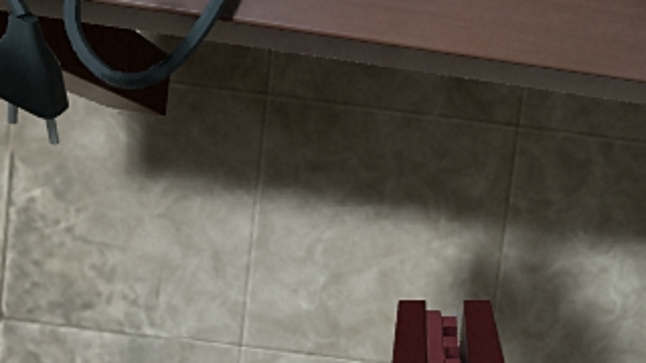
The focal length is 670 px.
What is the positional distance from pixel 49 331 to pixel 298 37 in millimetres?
971

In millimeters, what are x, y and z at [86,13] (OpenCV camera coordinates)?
(-86, -60, 275)

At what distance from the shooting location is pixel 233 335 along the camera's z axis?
1.046m

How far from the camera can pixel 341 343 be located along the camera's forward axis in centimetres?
102.3

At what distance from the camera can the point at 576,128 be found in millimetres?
999

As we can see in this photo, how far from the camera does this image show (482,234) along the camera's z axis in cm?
100.6

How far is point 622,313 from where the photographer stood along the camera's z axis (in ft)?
3.181

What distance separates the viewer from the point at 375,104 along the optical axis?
104.1 centimetres

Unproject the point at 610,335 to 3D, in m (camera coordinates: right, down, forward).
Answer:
(0.446, 0.237, 0.969)

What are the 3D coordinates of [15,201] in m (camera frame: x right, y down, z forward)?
(-0.464, 0.039, 1.103)

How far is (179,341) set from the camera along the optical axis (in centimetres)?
105.6

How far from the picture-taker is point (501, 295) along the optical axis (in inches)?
39.21

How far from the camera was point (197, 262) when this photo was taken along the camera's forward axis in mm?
1061
